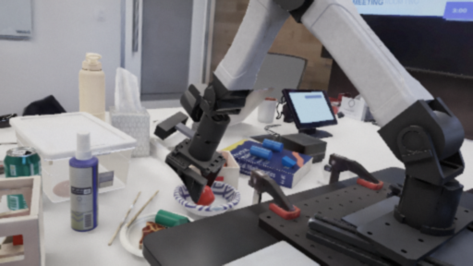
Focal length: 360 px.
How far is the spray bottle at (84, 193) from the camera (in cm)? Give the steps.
True size ≈ 4.9 cm
Edge pixels: (70, 193), (98, 193)
Size in pixels = 98 - 70 = 28 px
Distance from the camera = focal length * true size / size in pixels = 360 * 4.9 / 28 = 63.0 cm
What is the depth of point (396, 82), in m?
0.428
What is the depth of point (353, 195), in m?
0.582
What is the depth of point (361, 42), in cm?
45.7
